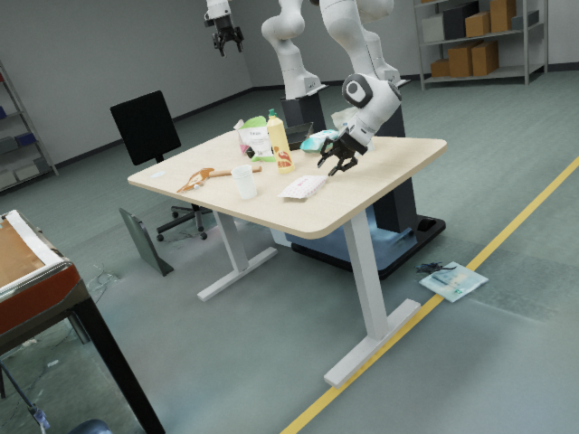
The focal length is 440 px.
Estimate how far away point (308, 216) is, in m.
1.28
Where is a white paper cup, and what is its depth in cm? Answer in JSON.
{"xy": [245, 179], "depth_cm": 149.0}
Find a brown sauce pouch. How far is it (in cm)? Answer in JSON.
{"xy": [200, 178], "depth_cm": 183.1}
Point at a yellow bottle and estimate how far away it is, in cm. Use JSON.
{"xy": [287, 161], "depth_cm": 164.2}
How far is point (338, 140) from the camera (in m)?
1.41
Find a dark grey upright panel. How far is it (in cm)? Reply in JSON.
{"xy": [139, 232], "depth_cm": 271.7}
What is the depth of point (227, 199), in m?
1.57
